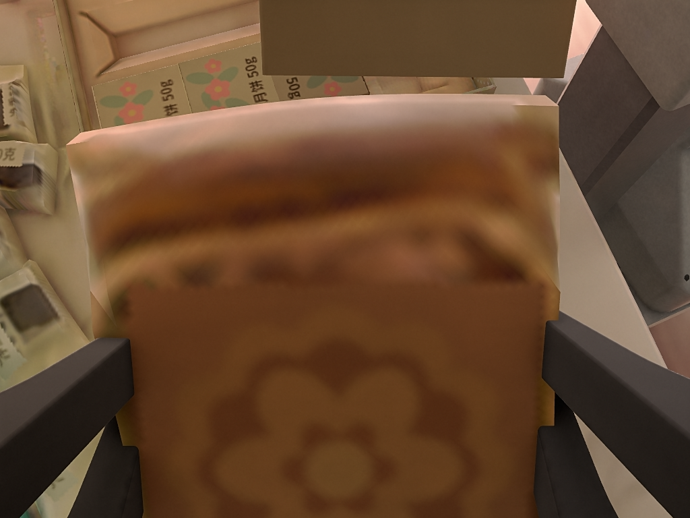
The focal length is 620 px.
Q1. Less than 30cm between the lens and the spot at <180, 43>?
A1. No

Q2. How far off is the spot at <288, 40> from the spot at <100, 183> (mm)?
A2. 89mm

